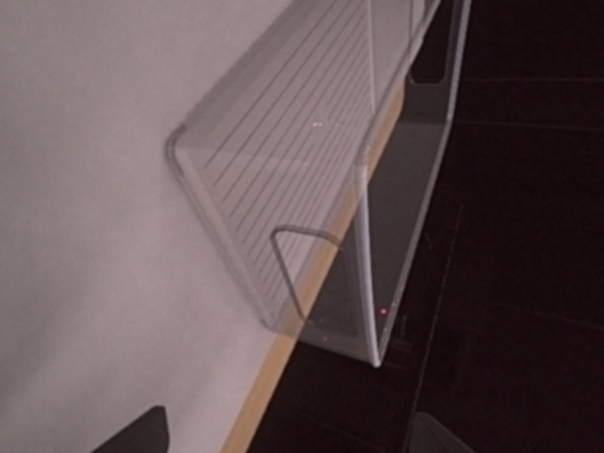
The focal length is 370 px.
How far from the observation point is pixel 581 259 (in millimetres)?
1270

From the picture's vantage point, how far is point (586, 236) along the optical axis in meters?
1.276

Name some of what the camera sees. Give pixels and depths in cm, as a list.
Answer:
- clear plastic bin (321,241): 28.7 cm

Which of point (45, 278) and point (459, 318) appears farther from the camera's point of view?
point (459, 318)

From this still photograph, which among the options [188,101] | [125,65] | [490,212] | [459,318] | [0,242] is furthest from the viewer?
[490,212]

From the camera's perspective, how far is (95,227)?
0.378ft

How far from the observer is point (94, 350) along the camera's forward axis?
121mm

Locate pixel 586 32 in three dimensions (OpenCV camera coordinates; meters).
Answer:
(0.840, -0.569, 1.178)

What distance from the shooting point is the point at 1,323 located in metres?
0.093

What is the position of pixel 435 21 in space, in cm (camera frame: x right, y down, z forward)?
(43.7, -66.8, 128.9)

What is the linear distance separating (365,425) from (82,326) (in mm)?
1433

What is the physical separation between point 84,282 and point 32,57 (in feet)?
0.211

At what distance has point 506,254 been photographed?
134.9 cm

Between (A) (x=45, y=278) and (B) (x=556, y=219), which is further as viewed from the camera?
(B) (x=556, y=219)

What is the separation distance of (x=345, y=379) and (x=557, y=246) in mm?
1028

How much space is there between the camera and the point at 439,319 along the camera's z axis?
3.911 ft

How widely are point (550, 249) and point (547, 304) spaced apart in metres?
0.225

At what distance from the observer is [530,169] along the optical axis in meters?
1.536
